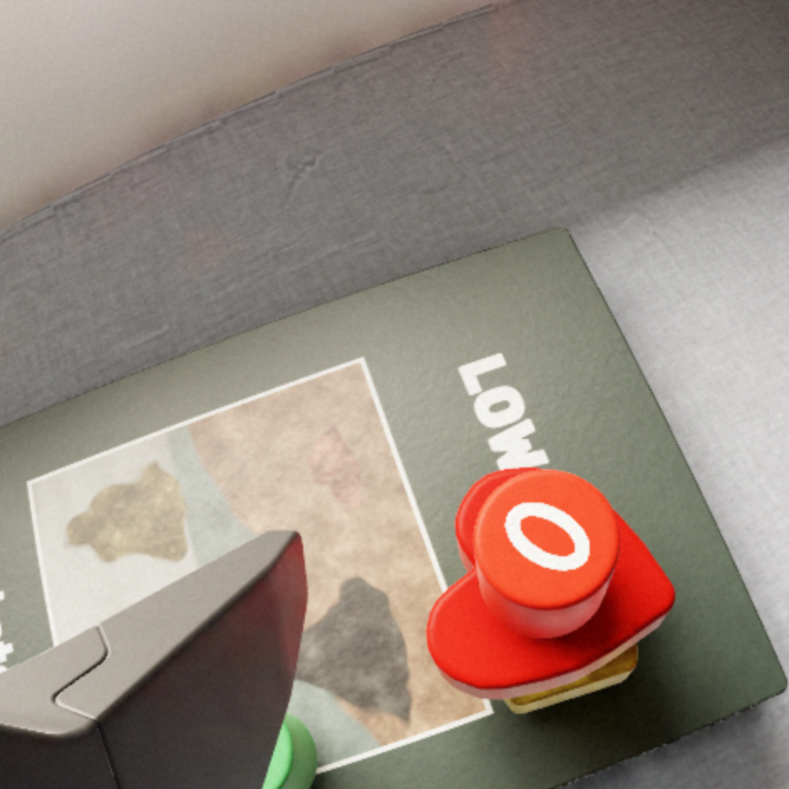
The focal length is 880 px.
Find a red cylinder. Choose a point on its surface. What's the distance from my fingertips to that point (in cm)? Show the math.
Where the fingertips would meet: at (557, 570), depth ≈ 11.0 cm
Red cylinder: at (526, 520), depth ≈ 16.8 cm
Forward = object depth - fingertip depth = 16.8 - 11.0 = 5.8 cm
Right of the fingertips ≈ 0.0 cm
Down from the fingertips ≈ -0.3 cm
Distance = √(forward² + right² + down²) = √(5.8² + 0.0² + (-0.3)²) = 5.8 cm
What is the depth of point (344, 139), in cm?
34.6
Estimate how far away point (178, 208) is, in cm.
33.7
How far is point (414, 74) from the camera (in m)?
0.359
